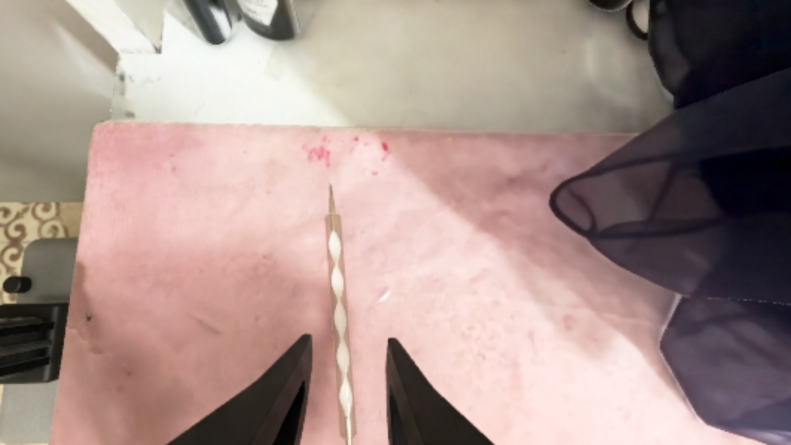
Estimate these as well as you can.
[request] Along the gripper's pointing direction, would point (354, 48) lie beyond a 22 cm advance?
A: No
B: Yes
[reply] A
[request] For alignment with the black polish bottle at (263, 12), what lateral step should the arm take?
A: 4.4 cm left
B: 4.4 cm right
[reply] A
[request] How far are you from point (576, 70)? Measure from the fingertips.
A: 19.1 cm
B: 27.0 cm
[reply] A
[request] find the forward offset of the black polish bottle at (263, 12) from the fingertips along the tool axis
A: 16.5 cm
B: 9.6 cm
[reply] B
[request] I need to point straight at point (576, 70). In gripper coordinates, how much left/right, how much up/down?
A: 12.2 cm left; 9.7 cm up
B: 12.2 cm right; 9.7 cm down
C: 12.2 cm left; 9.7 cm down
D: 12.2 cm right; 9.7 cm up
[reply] D
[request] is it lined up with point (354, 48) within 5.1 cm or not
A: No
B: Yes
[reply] A
